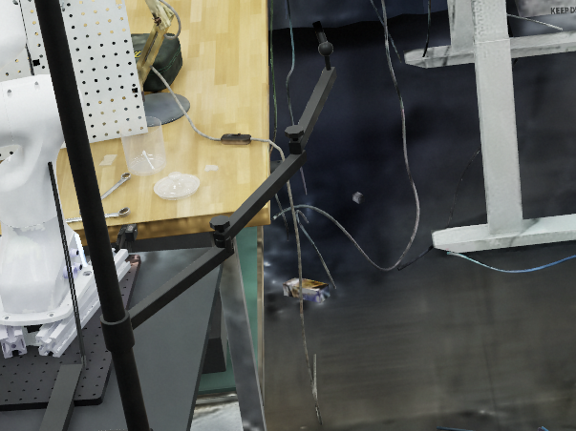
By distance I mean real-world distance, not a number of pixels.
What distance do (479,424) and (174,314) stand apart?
44.63 inches

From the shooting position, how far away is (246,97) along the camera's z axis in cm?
429.6

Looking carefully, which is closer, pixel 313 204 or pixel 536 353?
pixel 536 353

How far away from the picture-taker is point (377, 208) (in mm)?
5298

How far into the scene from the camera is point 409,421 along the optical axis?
14.605 ft

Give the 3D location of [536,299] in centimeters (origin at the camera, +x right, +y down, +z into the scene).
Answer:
(60.3, 20.5, 481.7)

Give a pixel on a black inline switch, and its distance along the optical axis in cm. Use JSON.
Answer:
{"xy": [230, 136], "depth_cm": 410.9}

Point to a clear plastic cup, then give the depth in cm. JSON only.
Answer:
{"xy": [140, 133], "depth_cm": 408.0}

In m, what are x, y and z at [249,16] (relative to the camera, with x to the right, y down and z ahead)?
(-0.090, -0.468, 4.666)

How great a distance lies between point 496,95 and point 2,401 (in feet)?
6.231

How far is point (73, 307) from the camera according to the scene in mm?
3436

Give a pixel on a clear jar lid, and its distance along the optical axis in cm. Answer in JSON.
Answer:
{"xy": [178, 190], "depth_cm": 394.4}

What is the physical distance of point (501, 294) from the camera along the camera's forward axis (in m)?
4.859

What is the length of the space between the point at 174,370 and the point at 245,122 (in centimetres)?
96.4

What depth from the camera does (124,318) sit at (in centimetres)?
288.8

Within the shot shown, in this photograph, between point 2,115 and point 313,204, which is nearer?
point 2,115

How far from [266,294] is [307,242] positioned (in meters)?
0.255

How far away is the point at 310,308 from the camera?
193.35 inches

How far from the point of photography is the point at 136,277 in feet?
11.870

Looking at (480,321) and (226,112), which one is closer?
(226,112)
